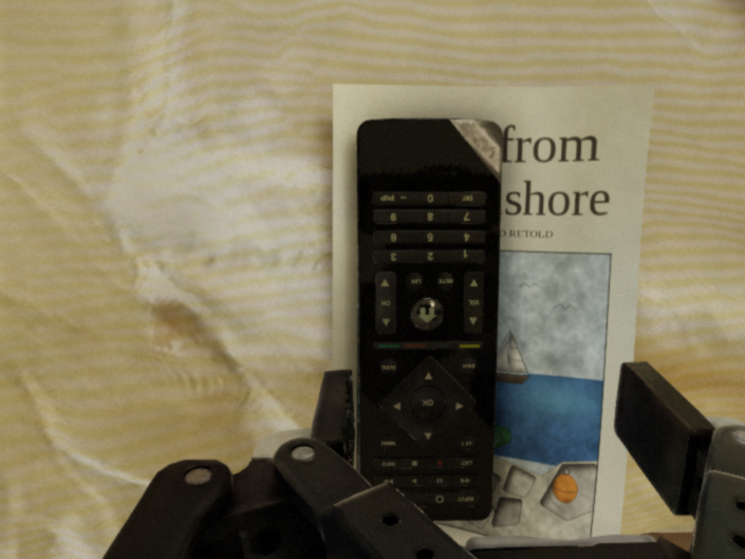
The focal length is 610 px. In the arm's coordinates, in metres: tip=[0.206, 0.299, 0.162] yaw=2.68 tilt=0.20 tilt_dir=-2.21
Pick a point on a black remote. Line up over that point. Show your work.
Black remote: at (416, 271)
Spot straight below the gripper: (445, 342)
Offset right in the picture ≈ -0.012 m
Offset up in the picture ≈ 0.028 m
Picture right, in the arm's axes = (cos(yaw), sin(yaw)) = (cos(2.68), sin(2.68)) = (-0.895, 0.445)
Picture up, in the arm's axes = (-sin(yaw), cos(yaw)) = (-0.445, -0.895)
Move = offset right × picture right + offset up × picture up = -0.012 × (-0.895, 0.445) + 0.028 × (-0.445, -0.895) = (-0.002, -0.030) m
New position = tip + move = (0.206, 0.299) + (-0.002, -0.030) = (0.204, 0.269) m
Length of the move = √((-0.002)² + (-0.030)²) = 0.030 m
Already lined up (within 0.02 m)? 0.030 ≥ 0.02, so no
